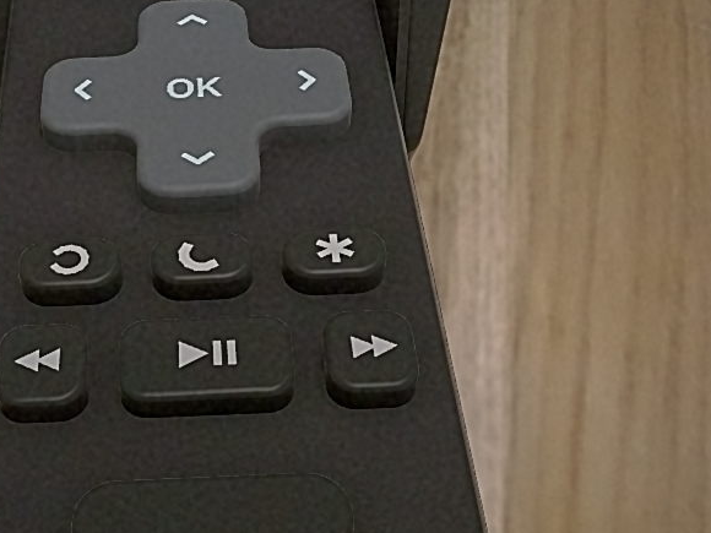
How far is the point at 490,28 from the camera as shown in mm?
293

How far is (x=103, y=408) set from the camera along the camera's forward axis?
9.0cm

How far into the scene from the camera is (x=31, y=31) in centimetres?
12.2

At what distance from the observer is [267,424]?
0.295 ft

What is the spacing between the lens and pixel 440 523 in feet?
0.280

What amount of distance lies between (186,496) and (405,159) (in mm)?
42

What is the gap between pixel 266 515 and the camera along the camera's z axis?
0.082 meters

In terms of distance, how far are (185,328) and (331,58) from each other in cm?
3.6

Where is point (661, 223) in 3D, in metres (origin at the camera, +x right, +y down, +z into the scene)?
(0.061, -0.008, 0.251)

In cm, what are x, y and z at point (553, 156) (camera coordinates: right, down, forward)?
(4.1, -2.3, 26.3)

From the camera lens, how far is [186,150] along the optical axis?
10.6 cm

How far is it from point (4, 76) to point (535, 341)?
0.133m

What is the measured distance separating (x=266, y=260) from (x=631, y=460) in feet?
0.415

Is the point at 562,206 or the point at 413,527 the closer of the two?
the point at 413,527

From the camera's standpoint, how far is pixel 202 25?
0.119m
